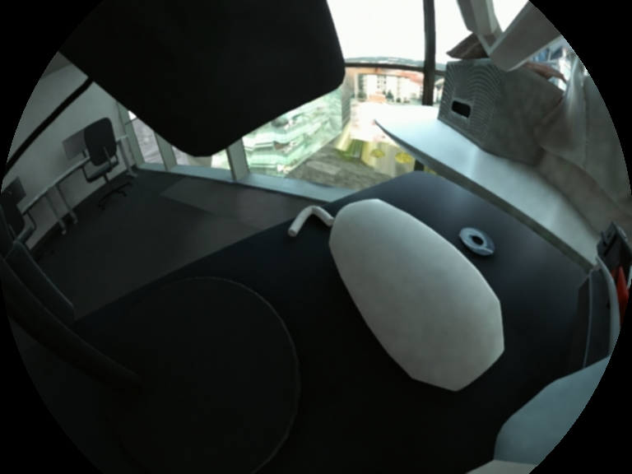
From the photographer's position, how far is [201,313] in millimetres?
78

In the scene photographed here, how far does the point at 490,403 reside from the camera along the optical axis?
1.78 inches

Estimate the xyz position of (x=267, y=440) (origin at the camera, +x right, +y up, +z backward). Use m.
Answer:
(-0.014, -0.059, -0.043)

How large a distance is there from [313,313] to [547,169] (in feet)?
1.292

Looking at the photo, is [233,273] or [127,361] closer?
[127,361]

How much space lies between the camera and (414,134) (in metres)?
0.305

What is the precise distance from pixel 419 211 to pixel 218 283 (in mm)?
126

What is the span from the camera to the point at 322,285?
95mm

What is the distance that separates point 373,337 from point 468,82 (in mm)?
471

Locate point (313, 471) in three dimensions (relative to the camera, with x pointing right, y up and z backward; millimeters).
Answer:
(-1, -70, -38)

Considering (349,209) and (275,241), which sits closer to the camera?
(349,209)

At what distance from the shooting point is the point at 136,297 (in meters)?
0.088

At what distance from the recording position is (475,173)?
0.195 metres

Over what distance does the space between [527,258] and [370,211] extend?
0.400 ft

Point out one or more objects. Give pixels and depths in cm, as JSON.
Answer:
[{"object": "washer", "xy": [466, 239], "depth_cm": 10.9}]

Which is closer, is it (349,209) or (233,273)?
(349,209)

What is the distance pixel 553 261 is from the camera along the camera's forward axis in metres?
0.089

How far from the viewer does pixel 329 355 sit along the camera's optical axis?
0.070 m
